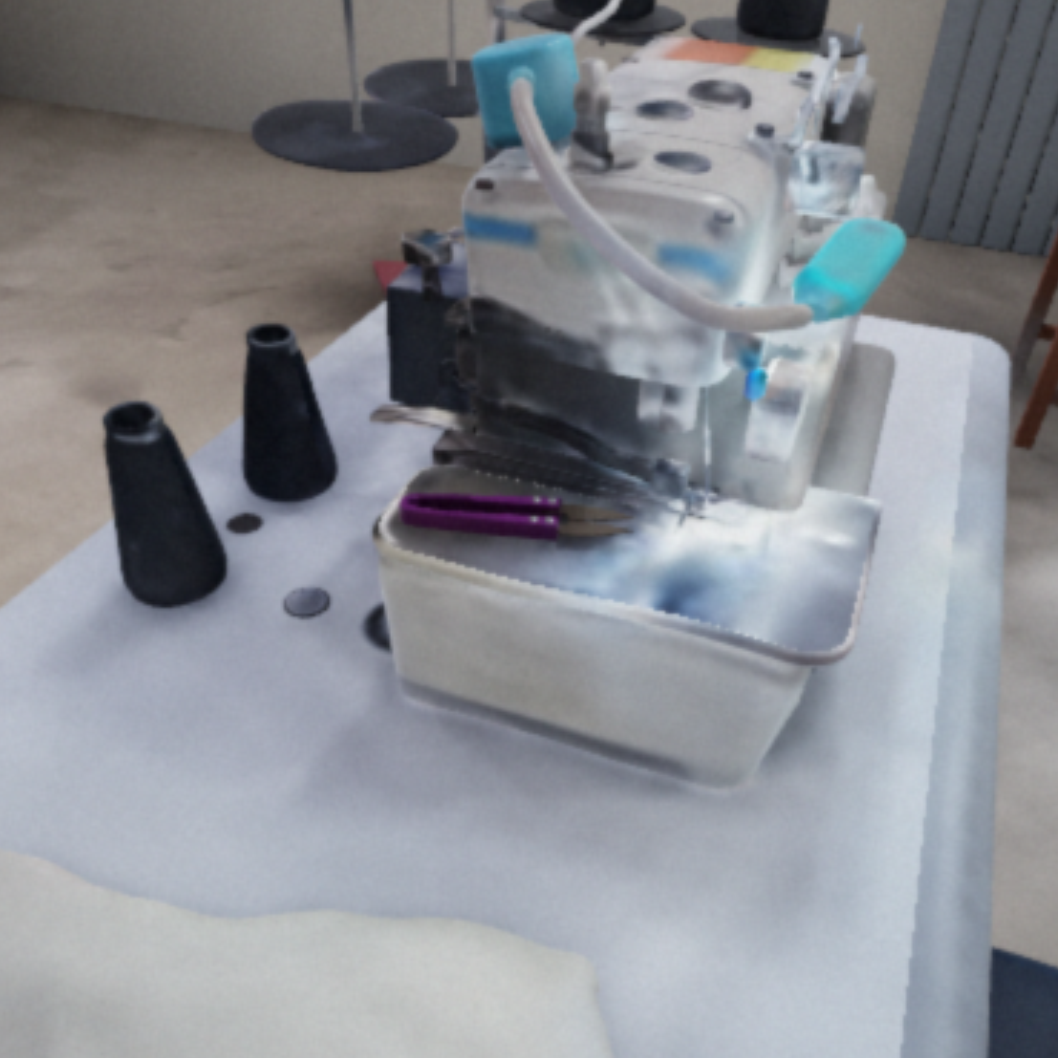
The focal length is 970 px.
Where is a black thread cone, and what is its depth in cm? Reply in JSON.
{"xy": [282, 465], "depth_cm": 61.1}
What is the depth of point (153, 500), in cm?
50.2
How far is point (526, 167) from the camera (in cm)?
37.6
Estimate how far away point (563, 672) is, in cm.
43.4
